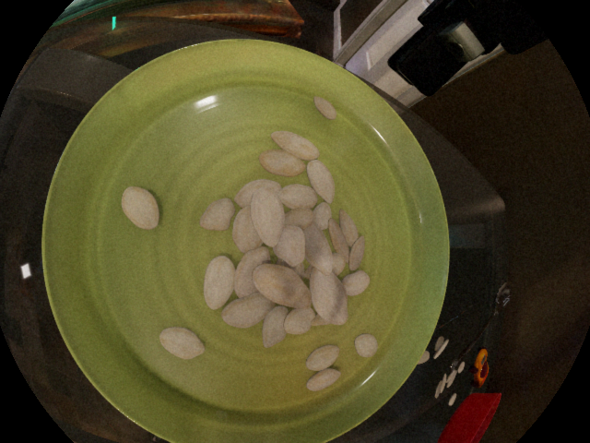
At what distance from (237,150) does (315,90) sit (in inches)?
2.27

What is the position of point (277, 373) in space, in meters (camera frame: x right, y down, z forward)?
(-0.007, 0.064, 0.075)

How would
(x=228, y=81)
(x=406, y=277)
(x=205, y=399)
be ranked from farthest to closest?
1. (x=406, y=277)
2. (x=228, y=81)
3. (x=205, y=399)

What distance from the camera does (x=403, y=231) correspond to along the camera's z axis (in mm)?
114

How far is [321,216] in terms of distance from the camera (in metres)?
0.089

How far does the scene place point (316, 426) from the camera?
6.6 centimetres

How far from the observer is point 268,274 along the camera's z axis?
0.245ft

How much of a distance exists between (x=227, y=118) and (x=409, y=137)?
0.327ft

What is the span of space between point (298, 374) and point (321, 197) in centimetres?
7.9

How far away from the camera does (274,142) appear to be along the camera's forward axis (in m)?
0.090

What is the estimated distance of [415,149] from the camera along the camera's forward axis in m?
0.109

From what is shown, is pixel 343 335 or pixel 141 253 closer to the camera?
pixel 141 253

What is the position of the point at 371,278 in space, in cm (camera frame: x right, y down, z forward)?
(3.8, 2.8, 10.0)

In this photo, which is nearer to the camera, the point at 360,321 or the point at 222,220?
the point at 222,220

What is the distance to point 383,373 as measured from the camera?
87 millimetres

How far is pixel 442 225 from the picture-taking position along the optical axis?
10.7 centimetres

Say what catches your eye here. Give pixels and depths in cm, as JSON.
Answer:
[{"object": "pumpkin seed", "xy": [224, 212], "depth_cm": 7.4}, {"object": "green plate", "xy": [112, 272], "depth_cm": 5.6}]

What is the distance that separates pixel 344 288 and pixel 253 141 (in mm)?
73
